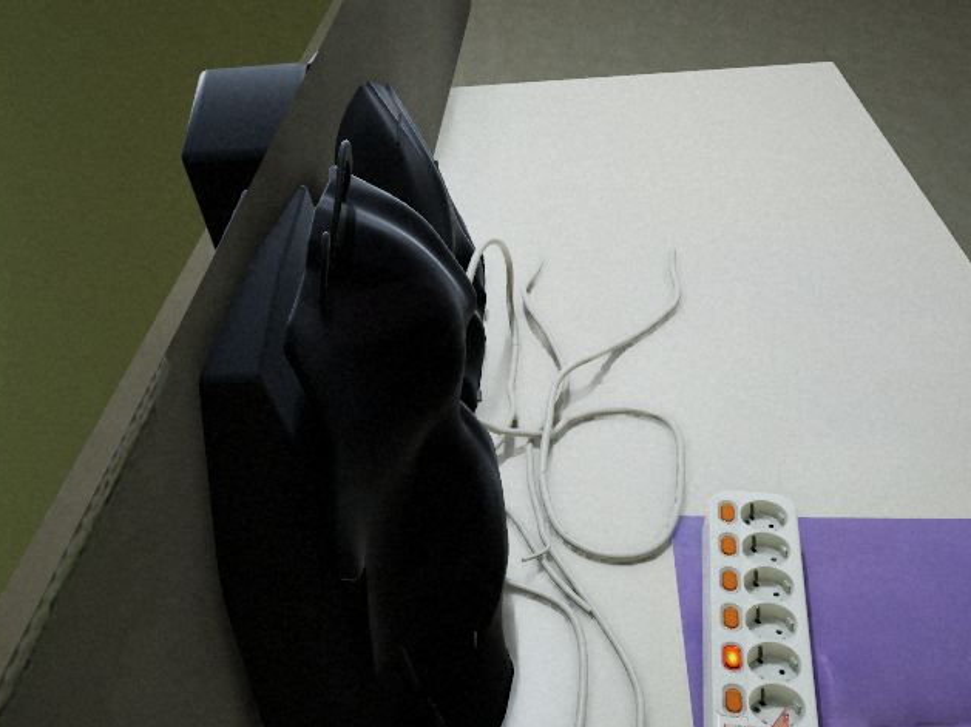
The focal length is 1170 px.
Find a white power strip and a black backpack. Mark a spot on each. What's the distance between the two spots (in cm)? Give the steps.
White power strip: at (744, 578), depth ≈ 96.6 cm
Black backpack: at (383, 652), depth ≈ 79.7 cm
Offset in the image plane ≈ 30.0 cm
Depth offset = 96.6 - 79.7 = 16.9 cm
Distance = √(offset in the image plane² + depth offset²) = √(30.0² + 16.9²) = 34.4 cm
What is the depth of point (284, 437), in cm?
70.6
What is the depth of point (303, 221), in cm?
88.1
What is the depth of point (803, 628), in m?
0.92
